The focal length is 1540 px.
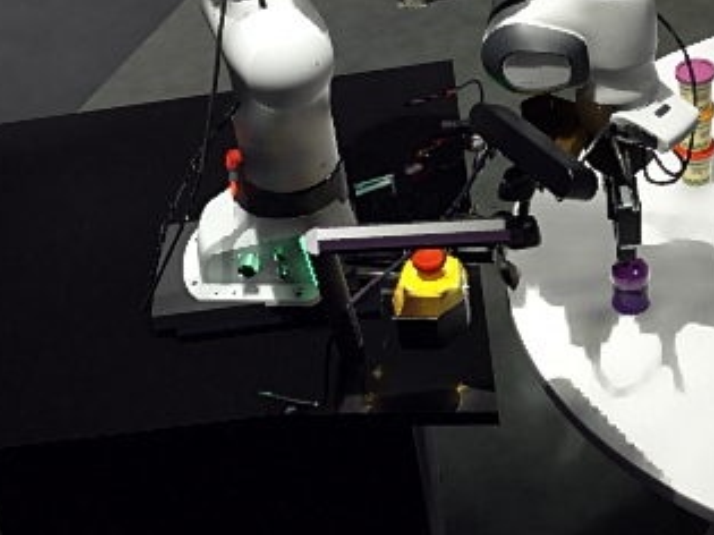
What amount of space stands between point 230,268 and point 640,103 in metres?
0.516

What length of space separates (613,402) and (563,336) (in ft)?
0.403

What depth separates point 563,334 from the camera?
1831 mm

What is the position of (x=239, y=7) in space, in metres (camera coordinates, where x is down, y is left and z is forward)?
(-0.266, 0.121, 1.589)

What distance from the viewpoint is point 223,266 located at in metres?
1.814

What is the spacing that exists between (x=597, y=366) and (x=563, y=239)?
0.232 m

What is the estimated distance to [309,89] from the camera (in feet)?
5.156

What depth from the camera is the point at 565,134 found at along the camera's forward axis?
1.656 meters

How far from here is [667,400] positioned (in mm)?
1728

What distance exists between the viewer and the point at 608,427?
1.710 meters

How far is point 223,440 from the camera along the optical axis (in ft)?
6.134

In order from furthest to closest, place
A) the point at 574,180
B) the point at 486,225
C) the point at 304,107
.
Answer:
the point at 304,107 → the point at 486,225 → the point at 574,180

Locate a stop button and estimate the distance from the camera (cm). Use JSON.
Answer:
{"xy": [429, 289], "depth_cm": 173.1}

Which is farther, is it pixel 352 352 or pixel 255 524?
pixel 255 524

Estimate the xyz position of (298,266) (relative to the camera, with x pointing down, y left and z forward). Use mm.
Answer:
(-1, 69, 1797)

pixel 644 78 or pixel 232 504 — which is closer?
pixel 644 78

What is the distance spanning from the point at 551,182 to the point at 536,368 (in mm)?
448

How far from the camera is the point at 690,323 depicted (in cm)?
181.4
